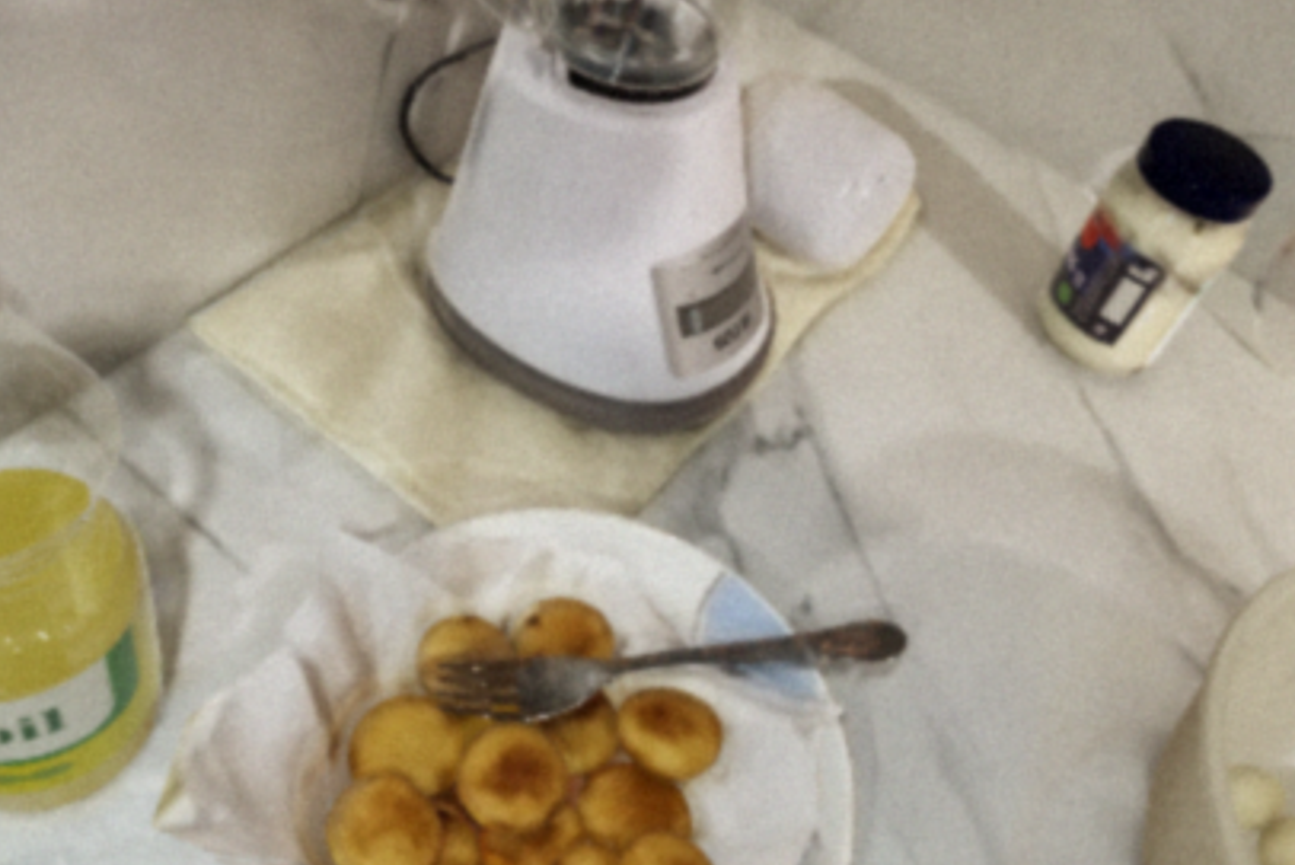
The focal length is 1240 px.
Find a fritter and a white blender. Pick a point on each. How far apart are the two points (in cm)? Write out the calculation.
Fritter: pixel (649, 716), depth: about 48.6 cm
White blender: pixel (607, 292), depth: about 57.3 cm
Difference in the image plane: about 16.7 cm
Depth difference = 57.3 - 48.6 = 8.7 cm
Straight-line distance = sqrt(difference in the image plane^2 + depth difference^2) = sqrt(16.7^2 + 8.7^2) = 18.8 cm
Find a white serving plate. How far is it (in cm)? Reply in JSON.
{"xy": [655, 560], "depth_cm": 52.0}
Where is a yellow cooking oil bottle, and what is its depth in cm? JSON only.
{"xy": [30, 649], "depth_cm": 36.5}
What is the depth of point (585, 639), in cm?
50.0
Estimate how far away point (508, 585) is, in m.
0.516
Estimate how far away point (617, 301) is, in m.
0.575
